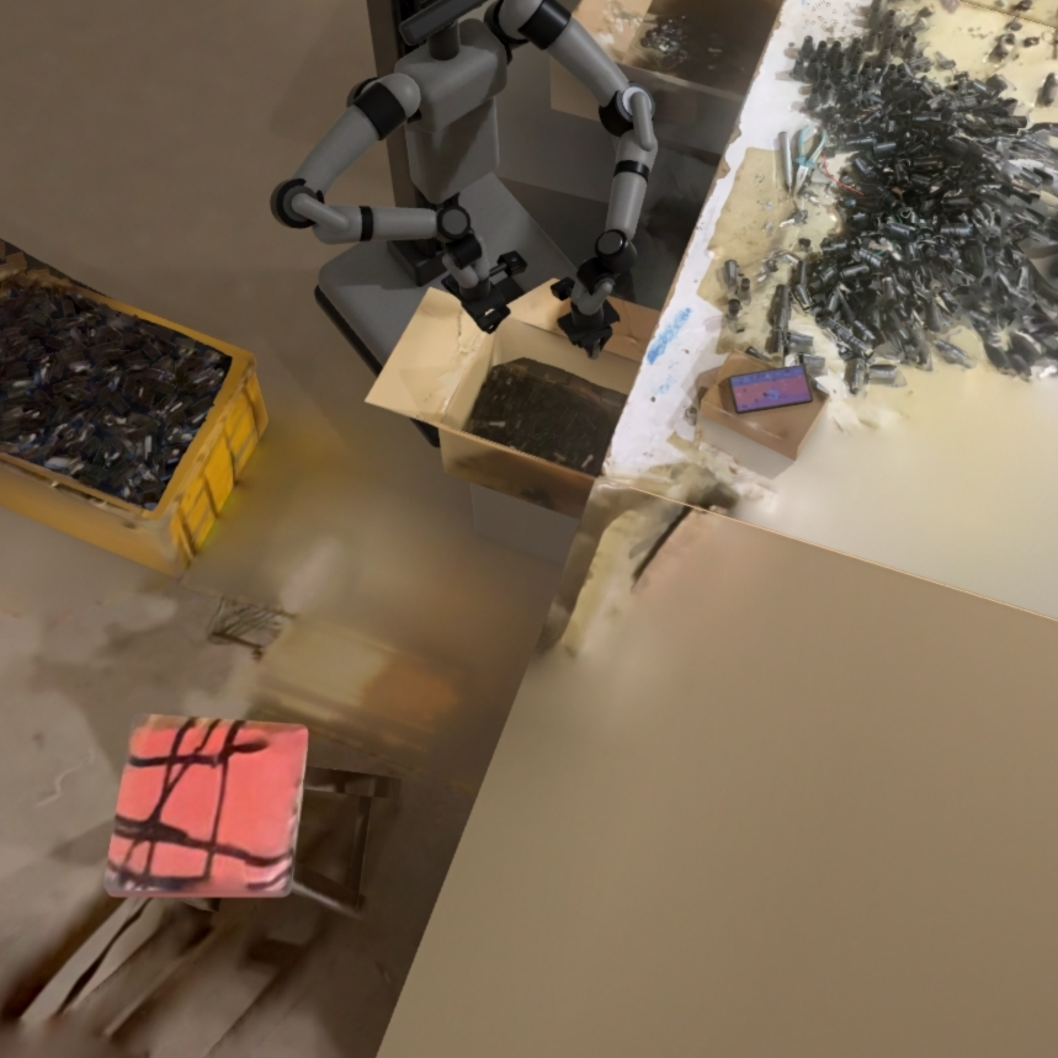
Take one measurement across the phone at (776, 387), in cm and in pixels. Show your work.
Actual size ≈ 14.3 cm
Endpoints: (731, 395), (810, 382)
Size in pixels = √((810 − 731)² + (395 − 382)²) = 80 px
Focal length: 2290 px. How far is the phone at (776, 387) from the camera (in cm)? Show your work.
Distance = focal length × actual size ÷ size in pixels = 2290 × 14.3 ÷ 80 = 409.3 cm
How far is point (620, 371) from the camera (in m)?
4.58
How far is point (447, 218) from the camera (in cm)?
412.5
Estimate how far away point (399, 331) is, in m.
4.95
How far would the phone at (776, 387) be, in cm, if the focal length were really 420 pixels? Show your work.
Distance = focal length × actual size ÷ size in pixels = 420 × 14.3 ÷ 80 = 75.1 cm
